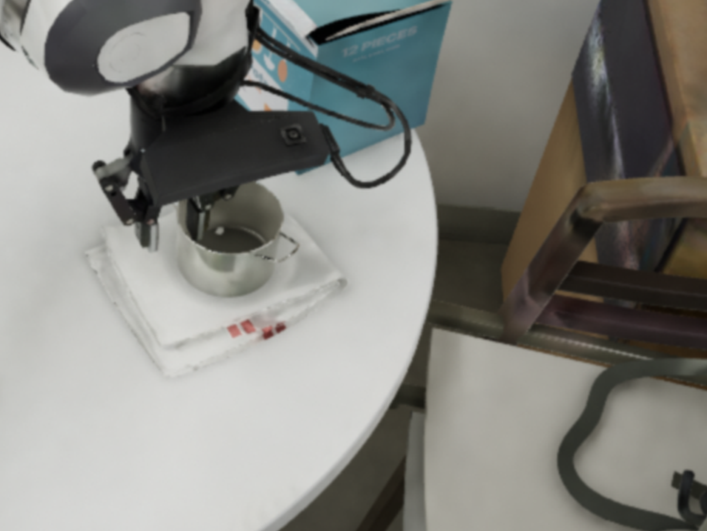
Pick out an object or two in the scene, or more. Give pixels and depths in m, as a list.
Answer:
- chair [499,445]: 1.207 m

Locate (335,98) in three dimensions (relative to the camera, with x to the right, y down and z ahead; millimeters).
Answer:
(-17, -158, 1115)

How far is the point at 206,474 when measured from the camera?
0.94 meters

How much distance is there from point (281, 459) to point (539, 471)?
13.85 inches

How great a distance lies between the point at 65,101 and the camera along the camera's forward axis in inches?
46.78

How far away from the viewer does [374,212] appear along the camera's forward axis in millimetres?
1149

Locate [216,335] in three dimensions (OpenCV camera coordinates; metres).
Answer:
(-0.118, 0.060, 1.021)

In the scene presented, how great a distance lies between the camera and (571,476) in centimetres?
119.3

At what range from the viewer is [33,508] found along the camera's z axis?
90.4cm

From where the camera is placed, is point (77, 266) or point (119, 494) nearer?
point (119, 494)

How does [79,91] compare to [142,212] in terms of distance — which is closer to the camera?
[79,91]

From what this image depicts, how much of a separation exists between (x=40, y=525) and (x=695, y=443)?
0.72 meters

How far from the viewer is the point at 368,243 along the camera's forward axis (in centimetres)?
112.2

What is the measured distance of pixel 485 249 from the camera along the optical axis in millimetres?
2149

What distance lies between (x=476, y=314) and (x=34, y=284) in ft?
1.54

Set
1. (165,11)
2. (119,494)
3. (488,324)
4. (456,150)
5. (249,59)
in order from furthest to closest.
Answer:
(456,150) → (488,324) → (119,494) → (249,59) → (165,11)

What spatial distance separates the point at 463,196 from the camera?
2.10 m

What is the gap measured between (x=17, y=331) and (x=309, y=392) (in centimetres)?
25.3
